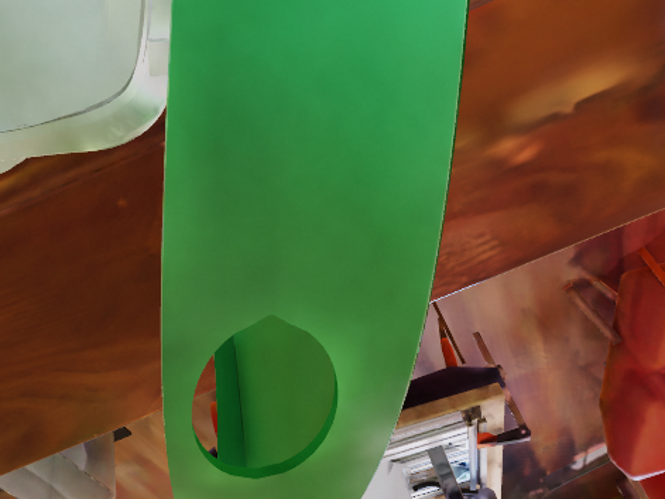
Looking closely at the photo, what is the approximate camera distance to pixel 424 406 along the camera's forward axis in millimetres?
1485

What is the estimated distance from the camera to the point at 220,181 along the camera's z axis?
0.280 feet

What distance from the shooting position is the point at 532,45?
45.1 cm

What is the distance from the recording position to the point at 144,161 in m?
0.434

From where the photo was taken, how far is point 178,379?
106mm

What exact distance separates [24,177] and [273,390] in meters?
0.265

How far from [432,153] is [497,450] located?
1637 mm

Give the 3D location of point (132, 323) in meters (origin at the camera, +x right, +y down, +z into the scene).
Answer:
(-0.148, 0.053, 0.538)

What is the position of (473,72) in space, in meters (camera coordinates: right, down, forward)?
(0.085, -0.108, 0.454)

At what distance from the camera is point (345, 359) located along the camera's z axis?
10.7 cm

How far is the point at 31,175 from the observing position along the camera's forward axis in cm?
42.9

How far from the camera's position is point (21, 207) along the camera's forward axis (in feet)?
1.422

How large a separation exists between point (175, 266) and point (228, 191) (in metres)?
0.013

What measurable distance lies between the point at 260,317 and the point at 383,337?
0.018m

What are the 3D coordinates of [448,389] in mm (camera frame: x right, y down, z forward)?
(220, 270, 1512)

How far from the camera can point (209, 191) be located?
0.282 feet
